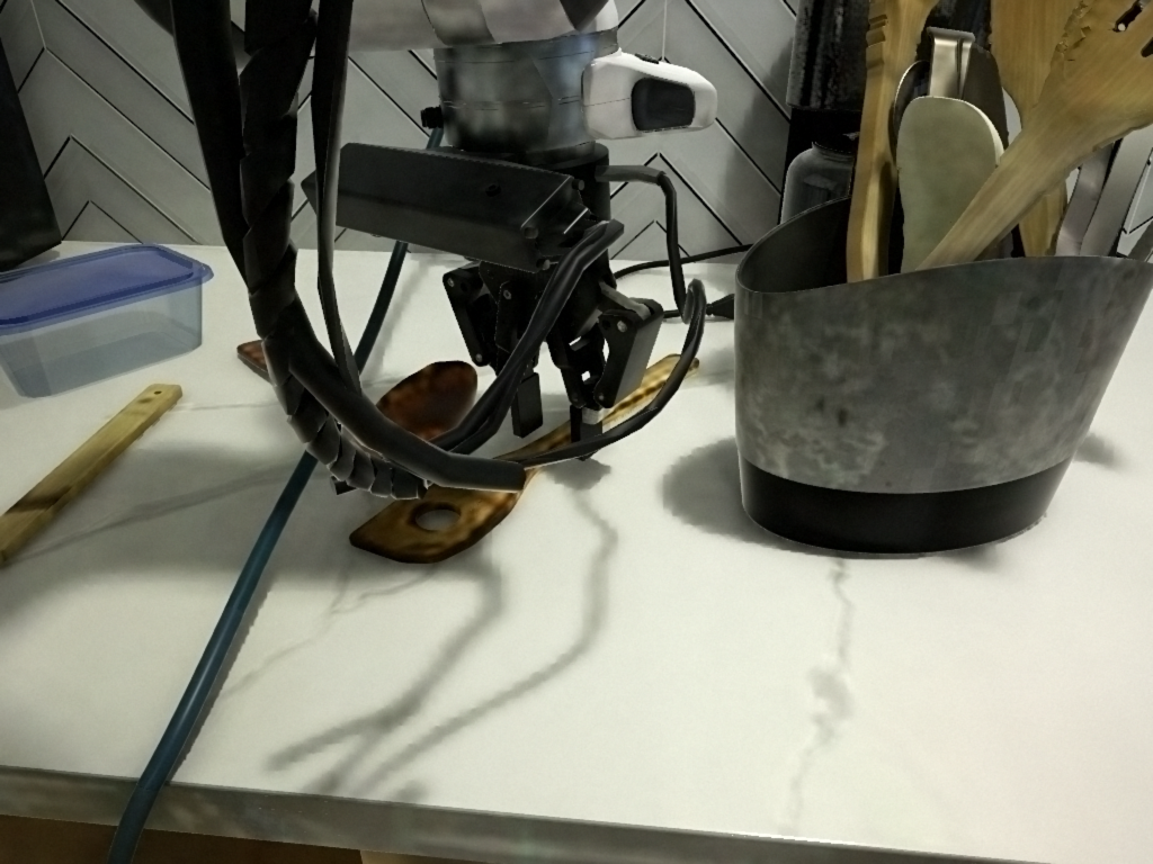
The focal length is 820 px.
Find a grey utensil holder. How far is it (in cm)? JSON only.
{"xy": [829, 405], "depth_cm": 37.8}
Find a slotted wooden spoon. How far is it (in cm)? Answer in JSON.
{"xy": [1057, 129], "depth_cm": 31.9}
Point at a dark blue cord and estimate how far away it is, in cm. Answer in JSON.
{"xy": [168, 749], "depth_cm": 30.1}
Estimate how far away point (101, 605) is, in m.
0.39
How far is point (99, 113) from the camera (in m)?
0.82
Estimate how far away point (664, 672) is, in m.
0.35
